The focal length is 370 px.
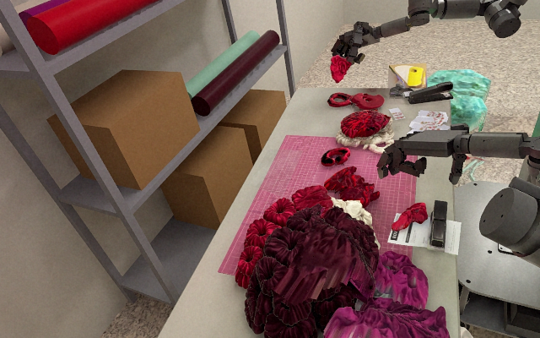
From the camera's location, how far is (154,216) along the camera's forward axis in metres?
1.874

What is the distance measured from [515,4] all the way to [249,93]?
1432 millimetres

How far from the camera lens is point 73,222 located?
141.9cm

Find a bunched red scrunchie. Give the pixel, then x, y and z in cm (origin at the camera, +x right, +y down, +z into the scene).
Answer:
[340, 70], at (26.1, -36.4, 136.6)

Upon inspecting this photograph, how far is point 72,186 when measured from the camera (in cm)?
137.7

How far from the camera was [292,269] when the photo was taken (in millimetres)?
716

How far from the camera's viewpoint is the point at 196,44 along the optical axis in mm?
1969

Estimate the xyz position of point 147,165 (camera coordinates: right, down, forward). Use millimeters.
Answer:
(-429, -13, 1290)

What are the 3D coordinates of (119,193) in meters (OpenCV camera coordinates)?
(-0.473, 0.078, 1.159)

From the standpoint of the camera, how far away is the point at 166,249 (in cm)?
179.6

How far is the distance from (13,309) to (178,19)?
1.410 meters

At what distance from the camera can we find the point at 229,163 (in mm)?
1776

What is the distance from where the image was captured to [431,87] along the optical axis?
133.9cm

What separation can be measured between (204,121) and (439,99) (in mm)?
933

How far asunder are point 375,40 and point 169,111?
0.812 metres

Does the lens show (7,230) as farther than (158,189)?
No

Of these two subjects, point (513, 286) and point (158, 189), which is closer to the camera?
point (513, 286)

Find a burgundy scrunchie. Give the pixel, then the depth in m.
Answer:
[302, 218], 0.831 m

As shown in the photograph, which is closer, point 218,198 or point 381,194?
point 381,194
